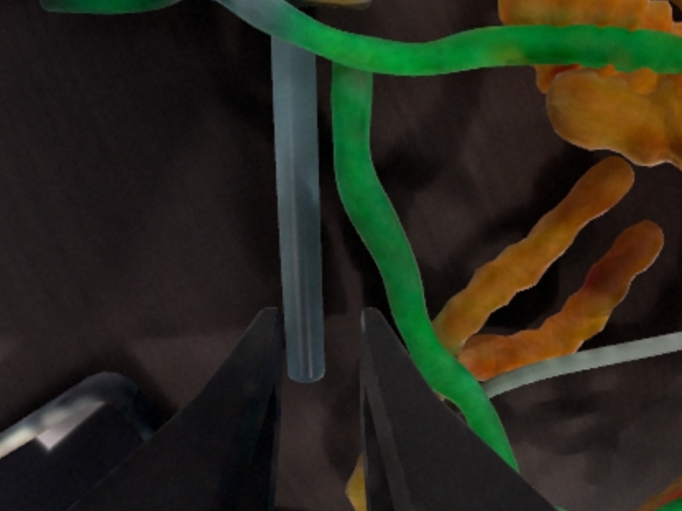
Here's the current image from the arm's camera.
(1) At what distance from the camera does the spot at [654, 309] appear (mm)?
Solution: 127 millimeters
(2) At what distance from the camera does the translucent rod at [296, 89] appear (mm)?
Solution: 88 millimeters
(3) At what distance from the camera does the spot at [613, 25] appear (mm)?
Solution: 66 millimeters
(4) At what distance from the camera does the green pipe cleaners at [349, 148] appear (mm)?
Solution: 88 millimeters
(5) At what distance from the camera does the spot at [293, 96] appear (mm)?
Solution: 89 millimeters
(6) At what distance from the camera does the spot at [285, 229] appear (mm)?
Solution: 97 millimeters
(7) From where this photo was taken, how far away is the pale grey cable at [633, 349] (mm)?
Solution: 97 millimeters
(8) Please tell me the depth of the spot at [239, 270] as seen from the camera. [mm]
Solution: 110 millimeters
